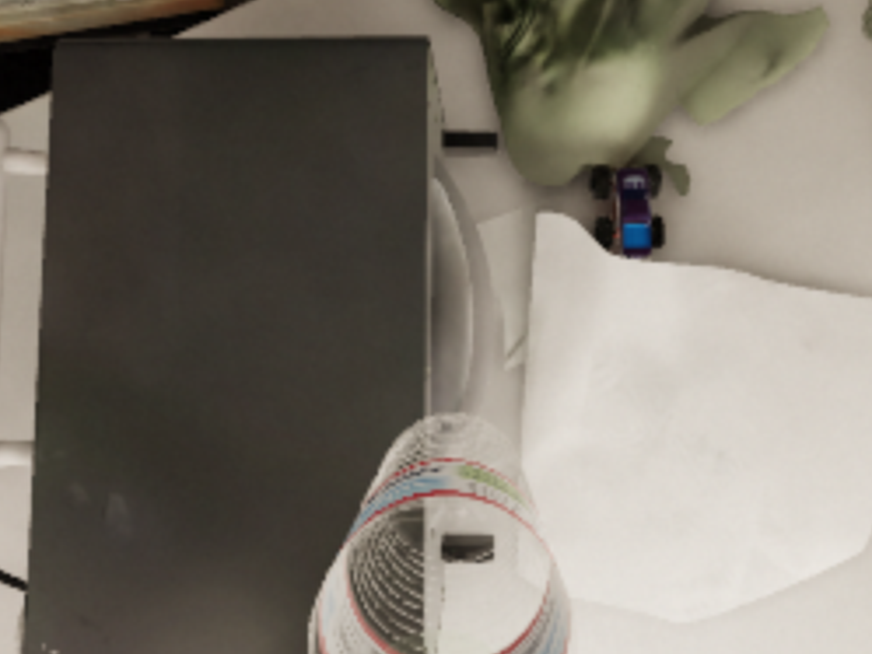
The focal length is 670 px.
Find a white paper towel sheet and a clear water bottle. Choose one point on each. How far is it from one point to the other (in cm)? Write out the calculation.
White paper towel sheet: at (632, 431), depth ~ 53.0 cm
Clear water bottle: at (400, 575), depth ~ 14.0 cm
Gap across the image ~ 15.7 cm
Depth gap = 53.0 - 14.0 = 39.0 cm
Total distance = sqrt(gap across the image**2 + depth gap**2) = sqrt(15.7**2 + 39.0**2) = 42.0 cm
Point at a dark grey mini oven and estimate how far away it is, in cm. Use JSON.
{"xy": [190, 183], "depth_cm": 34.9}
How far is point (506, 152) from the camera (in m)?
0.555
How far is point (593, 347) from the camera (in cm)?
51.4
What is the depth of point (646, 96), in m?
0.518
